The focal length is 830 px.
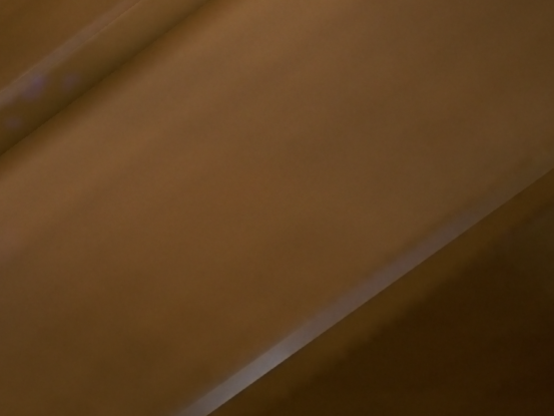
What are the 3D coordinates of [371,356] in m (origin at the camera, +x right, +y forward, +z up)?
(0.004, 0.034, -0.006)

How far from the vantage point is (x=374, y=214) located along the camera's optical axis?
0.035 metres

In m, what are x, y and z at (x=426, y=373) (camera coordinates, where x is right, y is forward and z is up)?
(0.006, 0.035, -0.007)

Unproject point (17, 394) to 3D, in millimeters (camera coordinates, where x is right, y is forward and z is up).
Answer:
(-12, 38, -9)

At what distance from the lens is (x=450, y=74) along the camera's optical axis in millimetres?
38

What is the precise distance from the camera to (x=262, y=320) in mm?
34

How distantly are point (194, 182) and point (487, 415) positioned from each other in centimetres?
1.8

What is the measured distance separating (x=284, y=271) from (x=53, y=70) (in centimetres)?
2.4

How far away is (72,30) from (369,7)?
0.020 meters

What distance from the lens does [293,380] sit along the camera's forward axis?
33 millimetres

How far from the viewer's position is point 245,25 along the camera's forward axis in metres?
0.048

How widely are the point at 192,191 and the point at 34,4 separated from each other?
2.8cm

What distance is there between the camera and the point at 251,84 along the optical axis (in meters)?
0.044

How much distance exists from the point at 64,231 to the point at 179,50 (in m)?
0.013

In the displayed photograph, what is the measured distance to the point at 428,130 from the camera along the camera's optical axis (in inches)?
1.44

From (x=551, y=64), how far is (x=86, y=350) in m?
0.024

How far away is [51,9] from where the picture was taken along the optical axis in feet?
0.189

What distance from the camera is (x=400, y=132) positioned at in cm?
3.7
